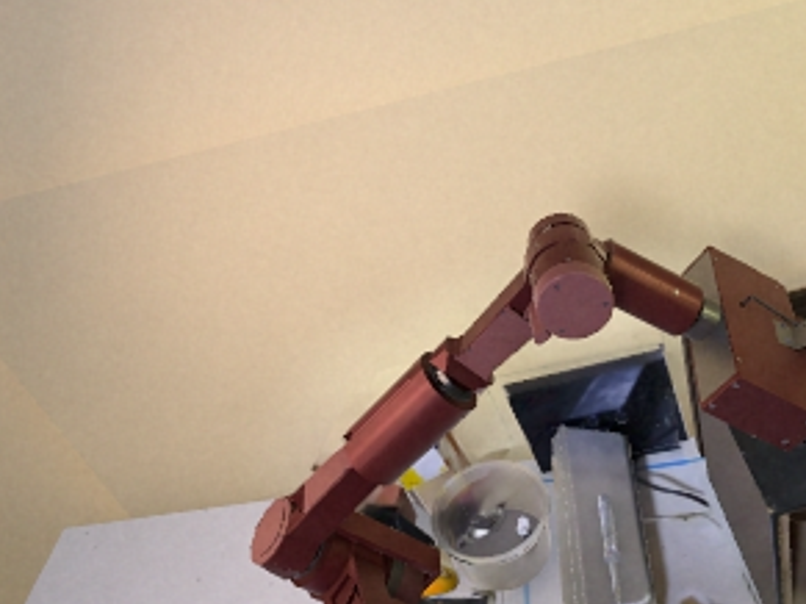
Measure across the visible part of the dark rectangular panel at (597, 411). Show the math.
True span ~ 20.3 cm
Edges: (521, 429), (675, 394)
Span in pixels = sqrt((675 - 521)**2 + (429 - 394)**2) = 158 px
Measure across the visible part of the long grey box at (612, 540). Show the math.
True span ~ 9.6 cm
Edges: (559, 547), (645, 537)
Span in pixels = sqrt((645 - 559)**2 + (547 - 537)**2) = 87 px
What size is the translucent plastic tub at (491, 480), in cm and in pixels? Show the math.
True span ~ 15.7 cm
Edges: (490, 459), (490, 590)
Span in pixels = 590 - 459 = 131 px
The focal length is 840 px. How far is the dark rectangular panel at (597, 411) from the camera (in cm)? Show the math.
Distance from the camera = focal length * true span / span in pixels = 840 * 20.3 / 158 = 107.9 cm
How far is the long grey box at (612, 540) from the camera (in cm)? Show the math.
Distance from the camera = focal length * true span / span in pixels = 840 * 9.6 / 87 = 92.7 cm
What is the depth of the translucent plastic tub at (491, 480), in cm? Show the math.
Distance from the camera = focal length * true span / span in pixels = 840 * 15.7 / 131 = 100.7 cm
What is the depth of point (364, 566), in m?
0.74
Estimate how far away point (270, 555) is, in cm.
71.9
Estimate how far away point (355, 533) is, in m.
0.74
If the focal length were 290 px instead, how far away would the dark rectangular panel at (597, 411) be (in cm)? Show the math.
Distance from the camera = focal length * true span / span in pixels = 290 * 20.3 / 158 = 37.3 cm
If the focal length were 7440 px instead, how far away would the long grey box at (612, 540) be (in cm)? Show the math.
Distance from the camera = focal length * true span / span in pixels = 7440 * 9.6 / 87 = 821.0 cm
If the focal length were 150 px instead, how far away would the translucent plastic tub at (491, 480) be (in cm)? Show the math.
Distance from the camera = focal length * true span / span in pixels = 150 * 15.7 / 131 = 18.0 cm
